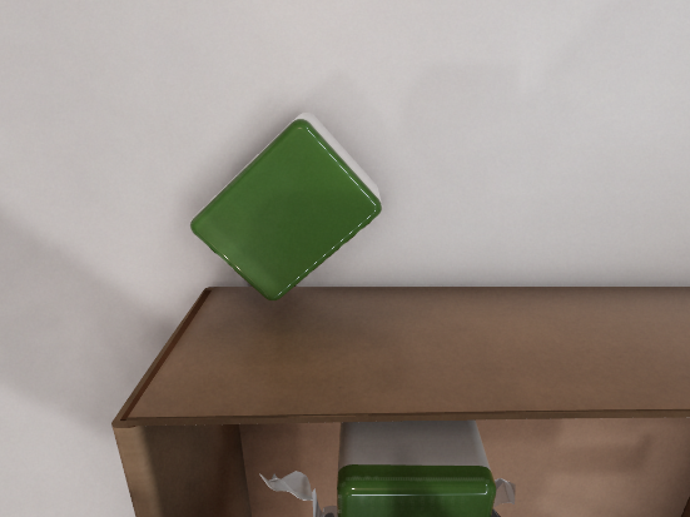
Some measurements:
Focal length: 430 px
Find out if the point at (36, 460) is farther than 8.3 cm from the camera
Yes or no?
Yes.

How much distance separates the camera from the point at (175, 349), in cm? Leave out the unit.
11.3

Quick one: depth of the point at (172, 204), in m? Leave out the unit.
0.137

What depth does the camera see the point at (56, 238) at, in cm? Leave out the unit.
14.2

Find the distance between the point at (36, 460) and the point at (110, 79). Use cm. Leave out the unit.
15.6

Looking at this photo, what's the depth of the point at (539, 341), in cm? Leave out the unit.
11.4

